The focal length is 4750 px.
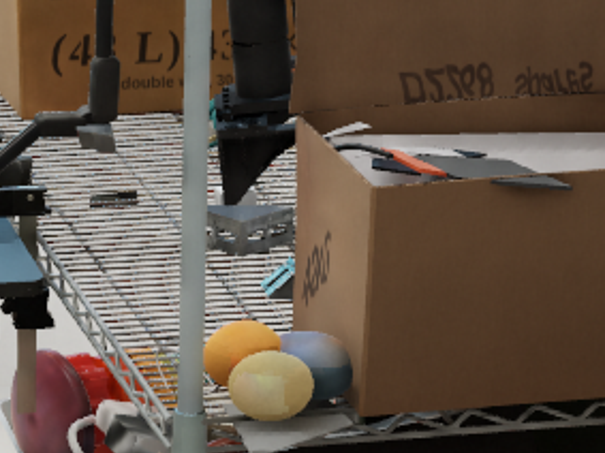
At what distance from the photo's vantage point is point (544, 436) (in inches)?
180.25

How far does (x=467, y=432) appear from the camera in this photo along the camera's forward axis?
426.8 cm

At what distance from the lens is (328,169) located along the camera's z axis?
168.63 inches

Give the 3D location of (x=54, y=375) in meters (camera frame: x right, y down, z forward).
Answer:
(-0.281, 0.169, 5.399)

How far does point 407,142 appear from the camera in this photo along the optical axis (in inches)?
171.72

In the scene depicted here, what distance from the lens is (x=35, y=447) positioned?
5.437 meters

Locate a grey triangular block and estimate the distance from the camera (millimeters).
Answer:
[264,216], 4685 millimeters

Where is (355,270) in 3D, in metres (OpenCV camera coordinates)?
(0.047, 0.039, 4.213)

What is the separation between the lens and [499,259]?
421.3cm

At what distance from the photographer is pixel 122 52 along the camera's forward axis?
513.3cm

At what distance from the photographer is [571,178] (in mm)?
4209
